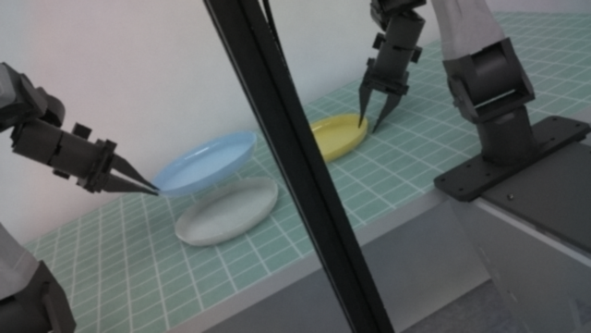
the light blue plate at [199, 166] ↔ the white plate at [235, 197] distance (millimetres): 98
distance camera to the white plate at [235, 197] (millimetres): 960
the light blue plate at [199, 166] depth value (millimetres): 899
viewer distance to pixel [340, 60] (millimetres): 1301
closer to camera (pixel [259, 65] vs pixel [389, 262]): pixel [259, 65]
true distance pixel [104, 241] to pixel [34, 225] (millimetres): 264
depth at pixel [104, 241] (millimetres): 1016
